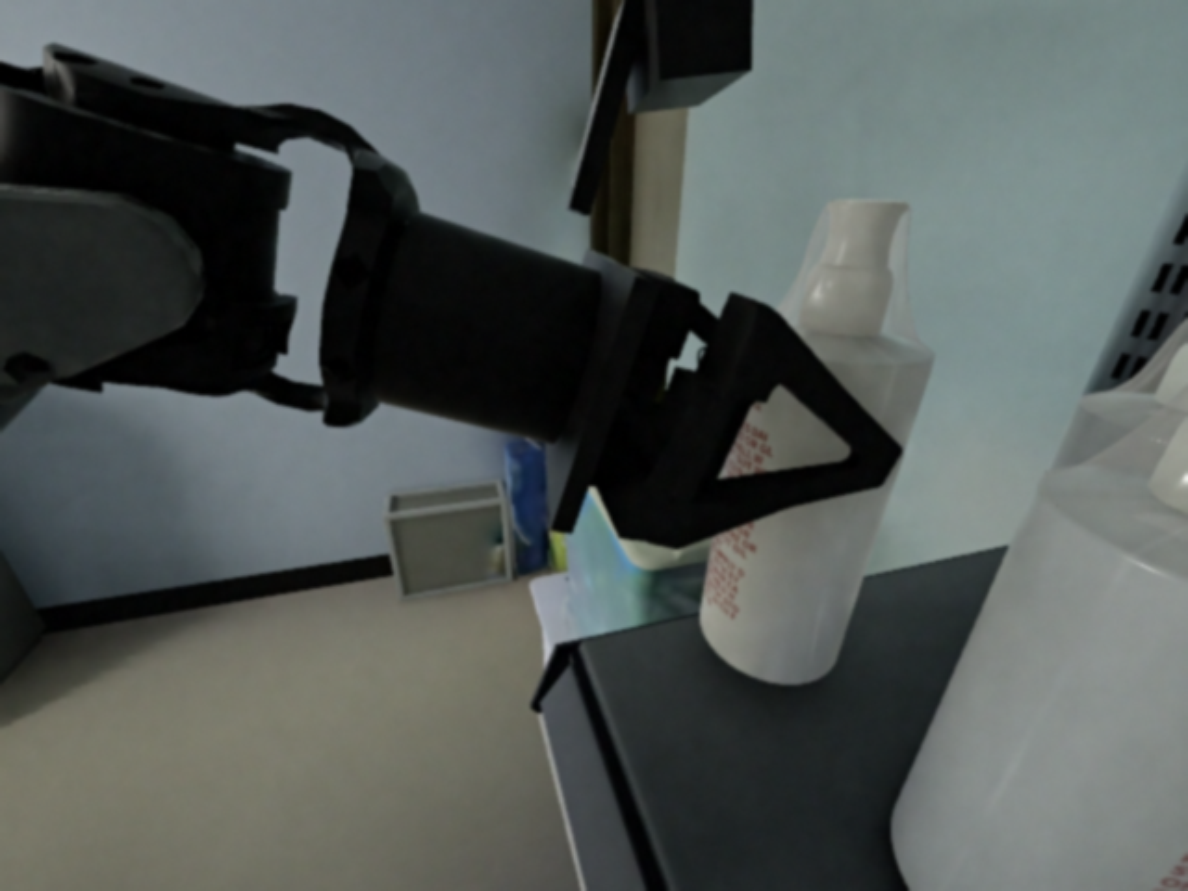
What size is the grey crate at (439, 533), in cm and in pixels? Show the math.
Actual size ≈ 42.9 cm
Opposite edges: (388, 548), (508, 531)
Size in the image = √((508 - 388)² + (548 - 531)²) = 121 px
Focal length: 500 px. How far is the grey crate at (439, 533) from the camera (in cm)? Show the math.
Depth = focal length · actual size / size in the image = 500 · 42.9 / 121 = 177.3 cm
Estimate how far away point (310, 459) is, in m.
1.759
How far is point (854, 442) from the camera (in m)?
0.145
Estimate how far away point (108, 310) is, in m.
0.104
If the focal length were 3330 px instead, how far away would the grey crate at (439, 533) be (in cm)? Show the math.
Depth = focal length · actual size / size in the image = 3330 · 42.9 / 121 = 1180.6 cm
